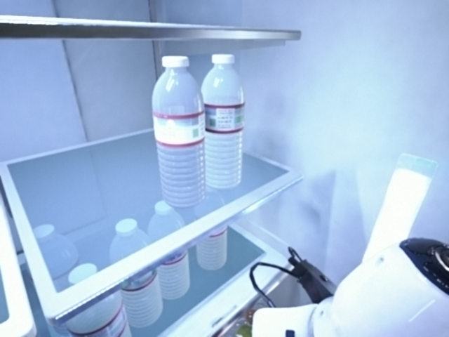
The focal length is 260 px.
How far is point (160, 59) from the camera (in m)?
0.660
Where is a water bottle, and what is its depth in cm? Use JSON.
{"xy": [177, 90], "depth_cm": 29.0}
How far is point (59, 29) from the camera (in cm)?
19.2
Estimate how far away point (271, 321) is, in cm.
26.0
